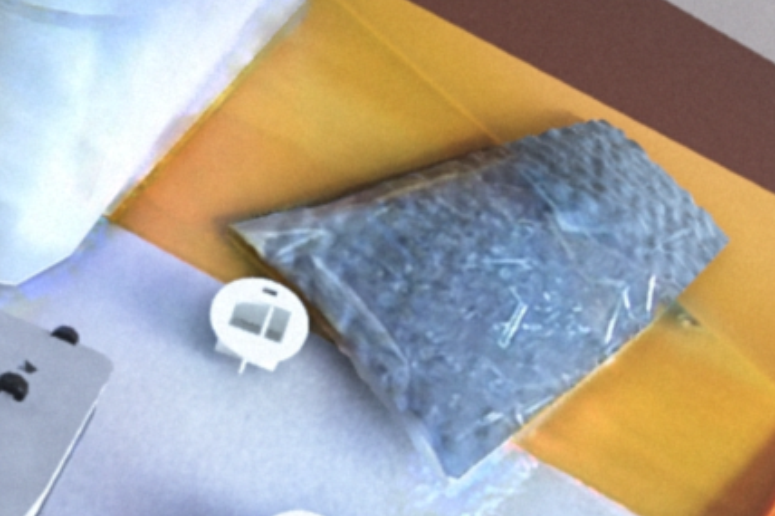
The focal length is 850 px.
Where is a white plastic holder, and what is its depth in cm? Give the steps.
Position in the image: (285, 323)
Endpoints: (212, 327), (307, 322)
Apparent size = √((307 - 212)² + (327 - 322)²) = 95 px
Actual size ≈ 3.2 cm
Depth = focal length · actual size / apparent size = 850 · 3.2 / 95 = 28.6 cm
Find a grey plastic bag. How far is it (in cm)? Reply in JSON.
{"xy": [531, 223], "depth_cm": 35.1}
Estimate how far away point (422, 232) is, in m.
0.33
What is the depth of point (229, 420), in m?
0.27
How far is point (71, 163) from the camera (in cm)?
23.6
